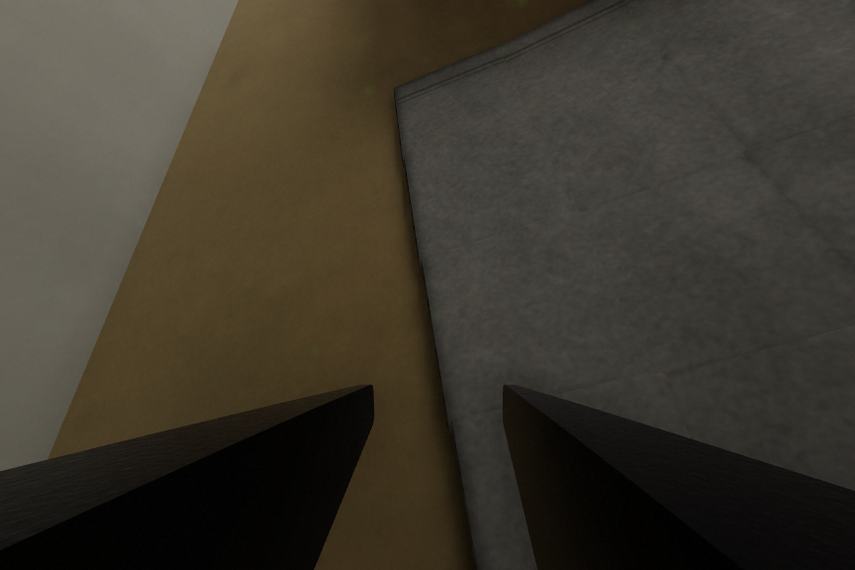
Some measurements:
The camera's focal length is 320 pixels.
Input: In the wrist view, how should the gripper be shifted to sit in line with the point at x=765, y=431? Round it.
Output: Right 4 inches / down 0 inches
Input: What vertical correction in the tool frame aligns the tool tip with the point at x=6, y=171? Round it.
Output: Up 4 inches
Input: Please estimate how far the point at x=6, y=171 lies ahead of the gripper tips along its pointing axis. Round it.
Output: 8 inches
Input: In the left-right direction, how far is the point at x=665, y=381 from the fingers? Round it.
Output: Right 3 inches
